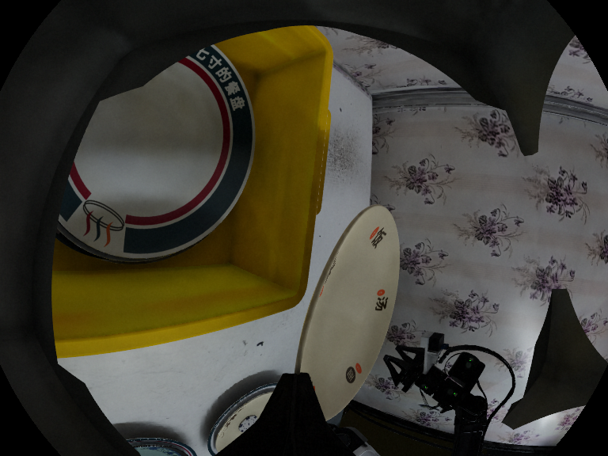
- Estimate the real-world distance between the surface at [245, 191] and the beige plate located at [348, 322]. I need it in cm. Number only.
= 15.5
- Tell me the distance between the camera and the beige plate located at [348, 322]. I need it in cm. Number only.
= 15.4
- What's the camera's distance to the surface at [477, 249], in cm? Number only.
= 43.6
